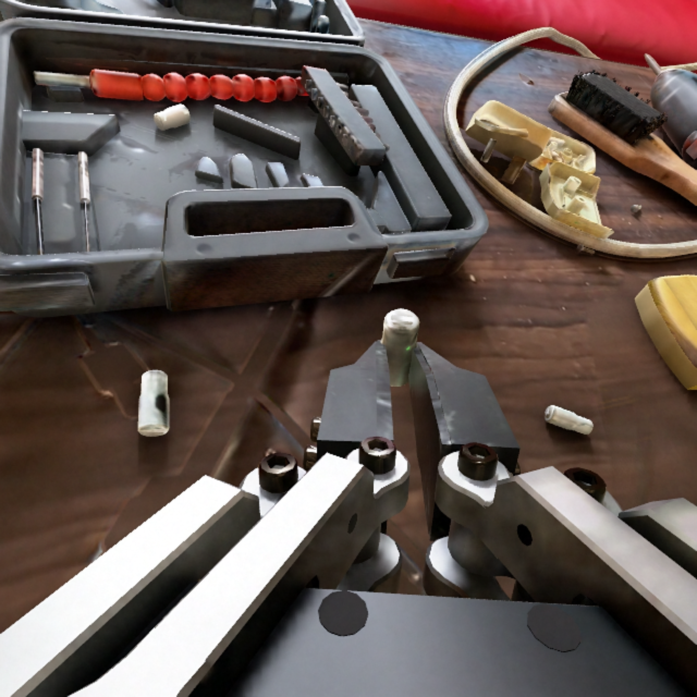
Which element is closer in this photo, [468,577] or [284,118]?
[468,577]

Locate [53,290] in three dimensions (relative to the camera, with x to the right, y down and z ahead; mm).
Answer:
(-100, -20, 157)

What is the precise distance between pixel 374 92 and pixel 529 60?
0.742 ft

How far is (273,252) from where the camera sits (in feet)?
0.605

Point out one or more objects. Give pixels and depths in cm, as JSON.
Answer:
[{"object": "wooden brush", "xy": [602, 126], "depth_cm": 35.3}, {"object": "small off-white cylinder", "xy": [401, 344], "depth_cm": 11.9}, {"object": "yellow power strip", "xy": [682, 339], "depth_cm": 23.8}, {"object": "cream plug", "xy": [493, 123], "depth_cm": 28.1}, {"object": "red flexible shaft", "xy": [129, 82], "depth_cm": 24.5}, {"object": "cream power cable", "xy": [640, 253], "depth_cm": 28.7}]

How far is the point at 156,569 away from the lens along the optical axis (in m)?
0.041

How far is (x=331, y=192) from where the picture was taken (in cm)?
21.2

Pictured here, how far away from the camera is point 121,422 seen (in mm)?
165

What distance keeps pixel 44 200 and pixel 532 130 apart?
10.43 inches

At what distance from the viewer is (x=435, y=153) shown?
0.252 m

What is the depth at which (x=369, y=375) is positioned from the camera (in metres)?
0.096

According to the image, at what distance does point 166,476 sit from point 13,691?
0.136 meters

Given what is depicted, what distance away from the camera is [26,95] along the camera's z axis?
230 millimetres

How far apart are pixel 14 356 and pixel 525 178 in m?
0.305

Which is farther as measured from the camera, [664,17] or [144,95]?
[664,17]

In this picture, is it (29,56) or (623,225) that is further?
(623,225)

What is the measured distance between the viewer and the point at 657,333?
9.89 inches

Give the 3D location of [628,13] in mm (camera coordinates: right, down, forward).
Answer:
(434, -519, 720)
